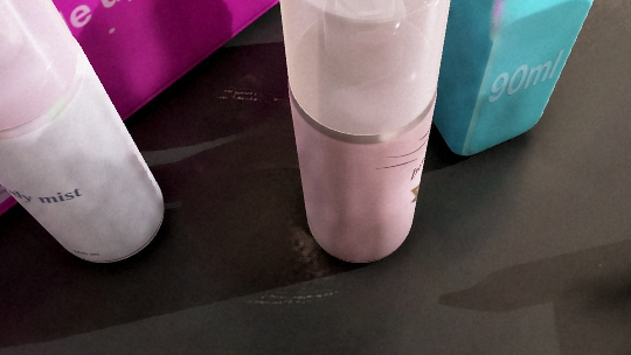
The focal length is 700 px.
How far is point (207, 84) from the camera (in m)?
0.378
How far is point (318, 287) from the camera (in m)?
0.335
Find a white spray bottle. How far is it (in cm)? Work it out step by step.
Location: (75, 148)
Edges: (13, 196), (128, 131)
Size in pixels = sqrt((128 - 13)^2 + (196 - 131)^2) = 132 px
True size ≈ 4.9 cm
Distance from the camera = focal length * true size / size in pixels = 700 * 4.9 / 132 = 26.0 cm
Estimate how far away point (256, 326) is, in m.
0.326
